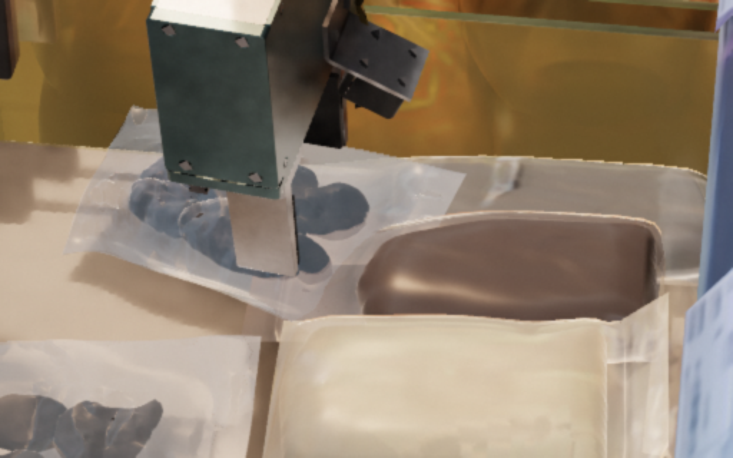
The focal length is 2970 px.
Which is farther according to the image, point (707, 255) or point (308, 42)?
point (308, 42)

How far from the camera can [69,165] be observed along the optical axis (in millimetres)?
1259

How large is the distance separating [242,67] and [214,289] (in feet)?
0.59

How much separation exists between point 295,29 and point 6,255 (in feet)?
0.69

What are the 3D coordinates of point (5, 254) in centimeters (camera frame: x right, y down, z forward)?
(-14.8, 1.0, 121.4)

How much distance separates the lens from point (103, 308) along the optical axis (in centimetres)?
118.8

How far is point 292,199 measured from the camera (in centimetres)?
114.6

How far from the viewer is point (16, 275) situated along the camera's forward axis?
120.4 cm

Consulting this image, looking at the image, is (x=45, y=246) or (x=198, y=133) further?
(x=45, y=246)

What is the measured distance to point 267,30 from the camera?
1027 millimetres

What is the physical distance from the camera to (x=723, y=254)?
72.9cm

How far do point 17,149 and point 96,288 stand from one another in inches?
3.89

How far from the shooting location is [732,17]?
813 mm

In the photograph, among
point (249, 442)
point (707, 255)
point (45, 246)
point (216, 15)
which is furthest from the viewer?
point (45, 246)

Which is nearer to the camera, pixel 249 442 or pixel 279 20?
pixel 279 20

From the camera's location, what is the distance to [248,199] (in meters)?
1.14

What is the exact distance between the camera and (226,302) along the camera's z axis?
1.19 m

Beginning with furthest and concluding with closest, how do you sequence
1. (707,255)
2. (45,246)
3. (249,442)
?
(45,246), (249,442), (707,255)

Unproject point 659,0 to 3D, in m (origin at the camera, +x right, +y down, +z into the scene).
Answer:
(0.120, -0.093, 1.214)

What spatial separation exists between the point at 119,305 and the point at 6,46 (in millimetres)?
124

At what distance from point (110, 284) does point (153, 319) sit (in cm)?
2.9

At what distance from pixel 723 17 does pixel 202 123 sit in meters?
0.30

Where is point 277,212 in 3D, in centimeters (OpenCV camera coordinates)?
(-3.4, -0.6, 114.3)
